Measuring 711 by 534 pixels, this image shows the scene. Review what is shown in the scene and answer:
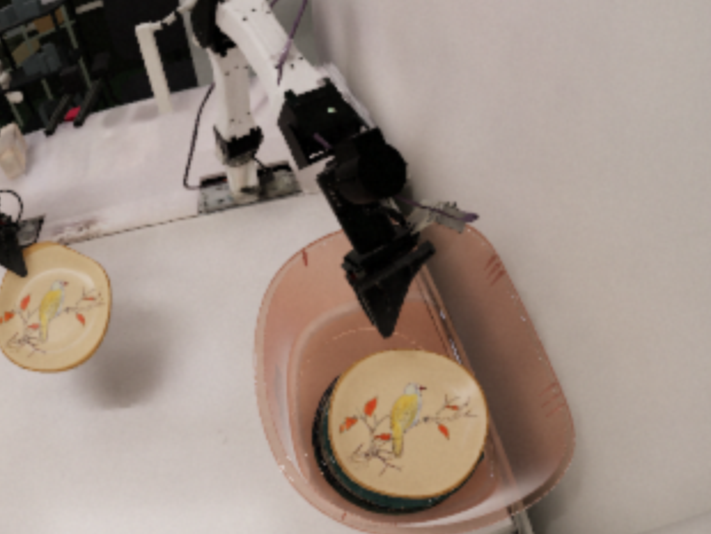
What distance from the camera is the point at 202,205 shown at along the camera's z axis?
33.54 inches

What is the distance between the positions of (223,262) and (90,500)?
1.569 feet

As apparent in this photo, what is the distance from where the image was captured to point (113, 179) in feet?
3.038

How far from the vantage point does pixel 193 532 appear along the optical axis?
46.8 centimetres

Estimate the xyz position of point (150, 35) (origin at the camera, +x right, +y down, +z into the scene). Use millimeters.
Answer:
(-532, -622, 936)

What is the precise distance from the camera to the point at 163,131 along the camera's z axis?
41.67 inches

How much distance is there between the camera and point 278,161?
0.959 metres

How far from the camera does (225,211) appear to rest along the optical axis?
85.4 cm

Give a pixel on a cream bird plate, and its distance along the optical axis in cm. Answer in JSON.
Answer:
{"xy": [56, 294], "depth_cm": 52.8}

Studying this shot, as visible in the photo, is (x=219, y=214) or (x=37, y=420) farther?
(x=219, y=214)

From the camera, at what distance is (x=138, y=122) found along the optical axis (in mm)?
1100

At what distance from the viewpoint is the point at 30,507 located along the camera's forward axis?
0.446m

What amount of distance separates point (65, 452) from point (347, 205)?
56.4cm

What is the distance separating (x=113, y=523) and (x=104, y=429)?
15.2 centimetres

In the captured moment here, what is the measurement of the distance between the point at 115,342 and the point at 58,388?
13.4 centimetres

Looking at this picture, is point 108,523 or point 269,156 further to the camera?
point 269,156

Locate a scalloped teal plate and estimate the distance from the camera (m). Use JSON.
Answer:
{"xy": [402, 500], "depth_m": 0.462}

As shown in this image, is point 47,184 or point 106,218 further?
point 47,184

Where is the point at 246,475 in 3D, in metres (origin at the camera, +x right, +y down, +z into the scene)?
(-0.141, 0.287, 0.527)
